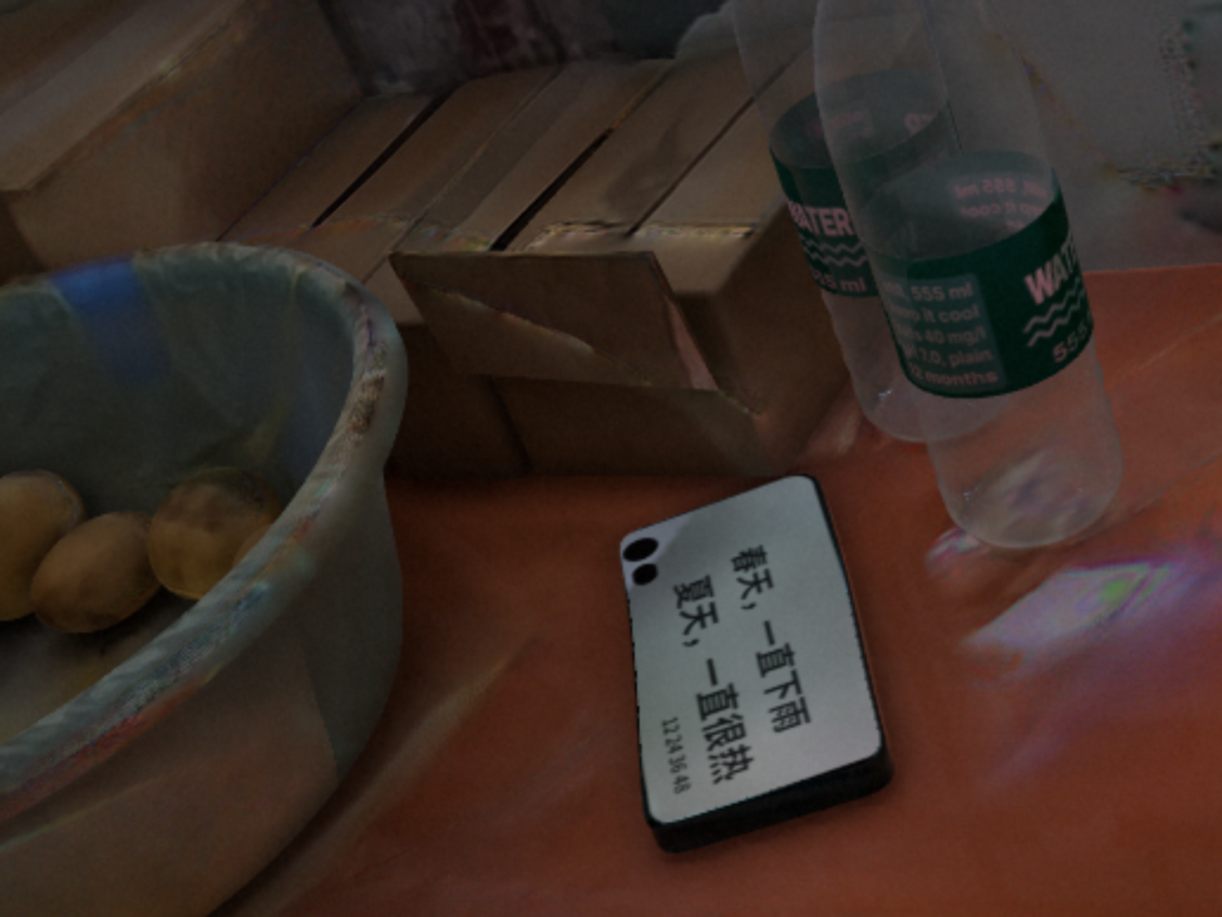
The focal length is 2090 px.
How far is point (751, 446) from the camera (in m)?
0.74
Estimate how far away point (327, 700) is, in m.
0.65
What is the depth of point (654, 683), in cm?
64.9
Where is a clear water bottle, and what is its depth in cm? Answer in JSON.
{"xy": [969, 295], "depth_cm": 60.1}
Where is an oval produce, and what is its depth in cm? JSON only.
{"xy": [105, 574], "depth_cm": 77.4}
